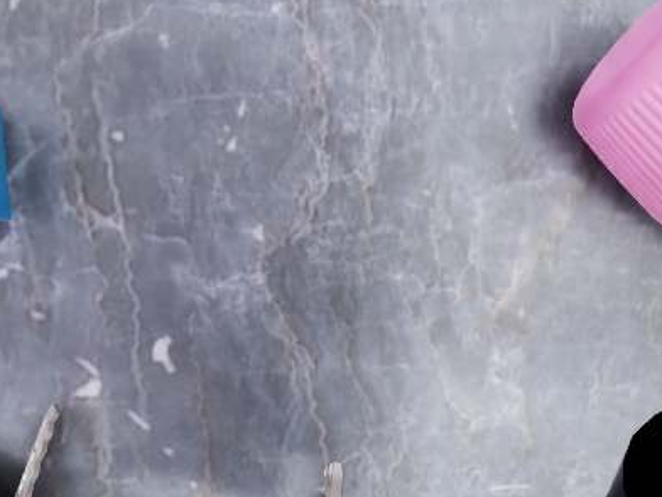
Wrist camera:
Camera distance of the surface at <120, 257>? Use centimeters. 12.0 centimeters
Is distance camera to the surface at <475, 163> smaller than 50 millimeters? No
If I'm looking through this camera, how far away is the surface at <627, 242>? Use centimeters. 10.4 centimeters
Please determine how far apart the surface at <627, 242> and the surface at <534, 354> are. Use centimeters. 4.4 centimeters
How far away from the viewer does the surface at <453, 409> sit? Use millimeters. 107 millimeters
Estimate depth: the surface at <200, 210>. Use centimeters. 11.8 centimeters
